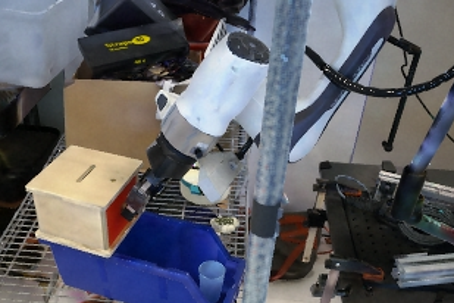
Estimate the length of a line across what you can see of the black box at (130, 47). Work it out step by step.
Real span ≈ 27.0 cm
Edge pixels: (83, 58), (182, 36)
Apparent span = √((182 − 83)² + (58 − 36)²) = 101 px
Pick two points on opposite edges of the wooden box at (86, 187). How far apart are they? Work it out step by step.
Real span ≈ 18.4 cm
Edge pixels: (73, 248), (95, 150)
Apparent span = √((95 − 73)² + (248 − 150)²) = 100 px
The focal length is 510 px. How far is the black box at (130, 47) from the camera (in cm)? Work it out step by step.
Depth = focal length × real span / apparent span = 510 × 27.0 / 101 = 136.3 cm
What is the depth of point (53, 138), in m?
1.984
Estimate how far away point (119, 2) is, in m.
1.496
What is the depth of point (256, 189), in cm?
46.3
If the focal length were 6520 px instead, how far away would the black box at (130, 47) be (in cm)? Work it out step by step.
Depth = focal length × real span / apparent span = 6520 × 27.0 / 101 = 1743.0 cm
